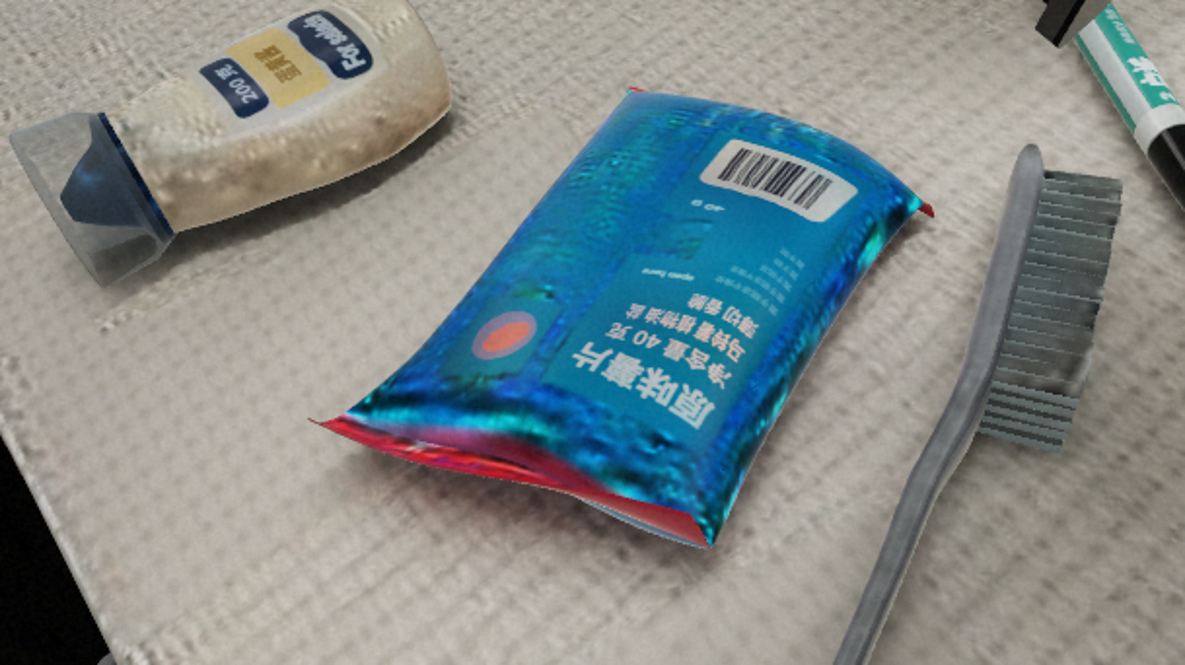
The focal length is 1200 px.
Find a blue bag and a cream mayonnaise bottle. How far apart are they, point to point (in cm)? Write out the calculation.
Blue bag: at (571, 391), depth: about 32.3 cm
Cream mayonnaise bottle: at (302, 109), depth: about 41.3 cm
Offset across the image: about 14.2 cm
Depth offset = 41.3 - 32.3 = 9.0 cm
Distance = sqrt(offset across the image^2 + depth offset^2) = sqrt(14.2^2 + 9.0^2) = 16.8 cm
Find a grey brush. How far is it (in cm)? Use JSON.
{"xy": [1036, 393], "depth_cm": 31.4}
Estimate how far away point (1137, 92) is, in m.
0.389
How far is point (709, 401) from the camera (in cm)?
31.9
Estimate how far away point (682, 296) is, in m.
0.337
